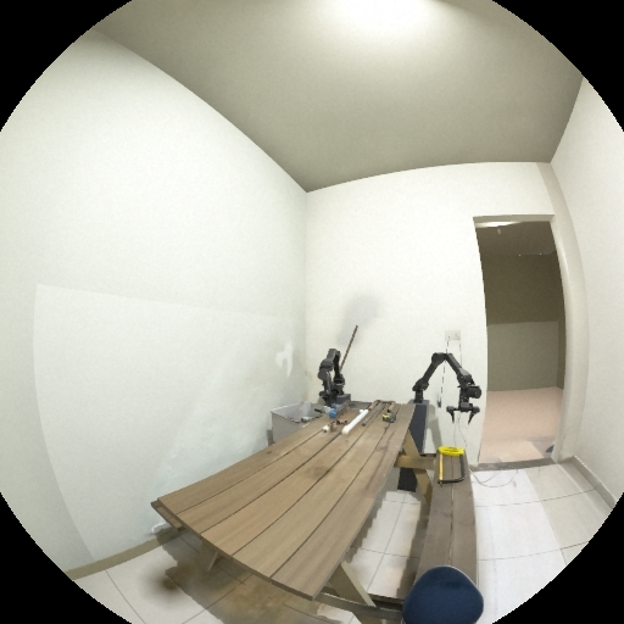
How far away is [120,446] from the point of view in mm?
723

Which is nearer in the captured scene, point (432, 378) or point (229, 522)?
point (229, 522)

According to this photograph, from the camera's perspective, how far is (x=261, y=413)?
1.64 m

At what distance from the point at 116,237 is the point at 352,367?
1.89 metres

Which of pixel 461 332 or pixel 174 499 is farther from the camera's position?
pixel 461 332

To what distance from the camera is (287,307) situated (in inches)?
79.42

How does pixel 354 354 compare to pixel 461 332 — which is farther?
pixel 354 354

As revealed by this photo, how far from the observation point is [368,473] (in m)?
0.68

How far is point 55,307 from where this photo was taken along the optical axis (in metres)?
0.55

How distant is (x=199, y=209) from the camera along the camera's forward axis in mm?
1207

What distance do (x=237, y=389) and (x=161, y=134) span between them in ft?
5.09

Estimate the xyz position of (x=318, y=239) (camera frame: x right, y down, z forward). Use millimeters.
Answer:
(64, -694, 2307)

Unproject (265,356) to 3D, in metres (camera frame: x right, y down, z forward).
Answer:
(-0.333, 0.316, 1.724)

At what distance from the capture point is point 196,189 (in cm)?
117.8

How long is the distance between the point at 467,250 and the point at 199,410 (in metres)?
2.15

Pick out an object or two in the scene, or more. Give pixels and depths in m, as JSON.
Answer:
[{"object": "yellow handled hacksaw", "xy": [452, 452], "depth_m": 1.119}]

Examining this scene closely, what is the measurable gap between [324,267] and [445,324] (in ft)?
3.83

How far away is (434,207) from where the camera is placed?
1798mm
